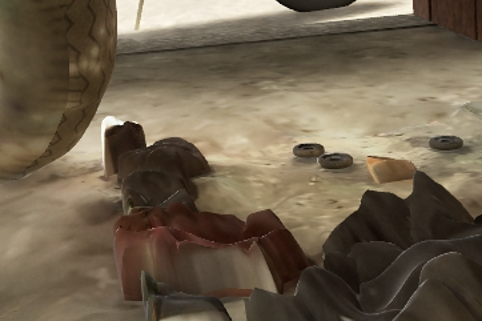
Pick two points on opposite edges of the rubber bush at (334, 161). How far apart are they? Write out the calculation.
Real size ≈ 2.9 cm
Opposite edges: (316, 161), (352, 161)
Size in pixels = 352 − 316 = 36 px
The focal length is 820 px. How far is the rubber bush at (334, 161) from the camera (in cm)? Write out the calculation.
Depth = focal length × real size / size in pixels = 820 × 2.9 / 36 = 66.1 cm
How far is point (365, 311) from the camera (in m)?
0.410
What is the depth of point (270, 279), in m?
0.449
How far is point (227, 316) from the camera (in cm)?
39.6
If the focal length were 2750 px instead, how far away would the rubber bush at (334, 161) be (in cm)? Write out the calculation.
Depth = focal length × real size / size in pixels = 2750 × 2.9 / 36 = 221.5 cm
